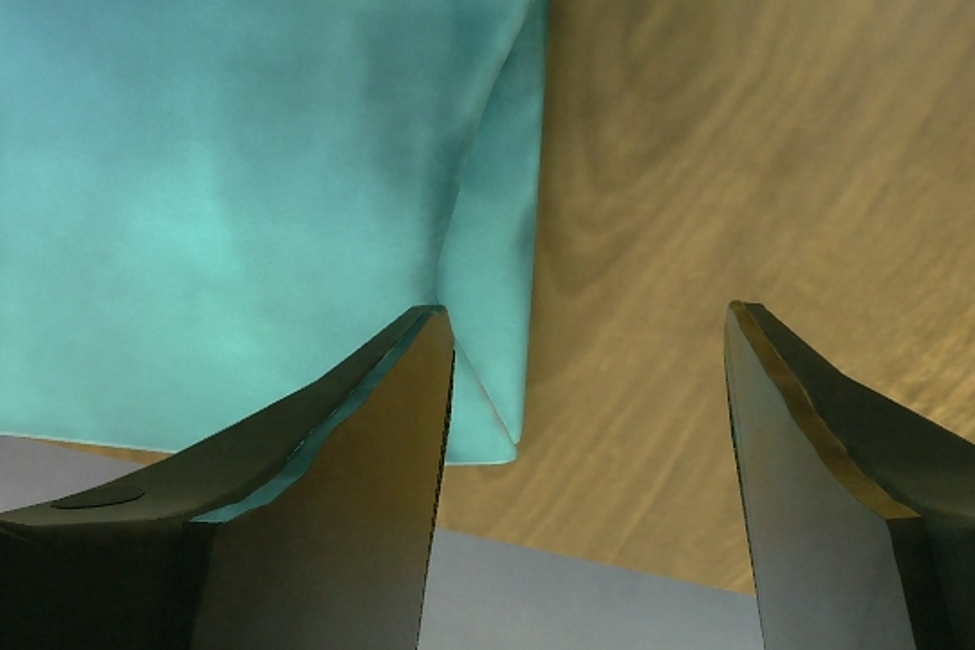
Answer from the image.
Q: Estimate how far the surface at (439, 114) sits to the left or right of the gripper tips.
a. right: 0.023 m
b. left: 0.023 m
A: b.
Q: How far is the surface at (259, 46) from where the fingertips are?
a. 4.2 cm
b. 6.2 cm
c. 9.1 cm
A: b.
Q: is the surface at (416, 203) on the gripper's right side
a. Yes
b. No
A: b.
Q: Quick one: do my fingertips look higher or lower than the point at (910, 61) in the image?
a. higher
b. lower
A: b.
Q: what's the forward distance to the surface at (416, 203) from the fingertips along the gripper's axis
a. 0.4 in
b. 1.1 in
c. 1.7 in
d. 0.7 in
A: b.
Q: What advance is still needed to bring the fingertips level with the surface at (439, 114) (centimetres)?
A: 3.0 cm
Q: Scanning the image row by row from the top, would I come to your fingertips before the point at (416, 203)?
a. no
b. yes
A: a.
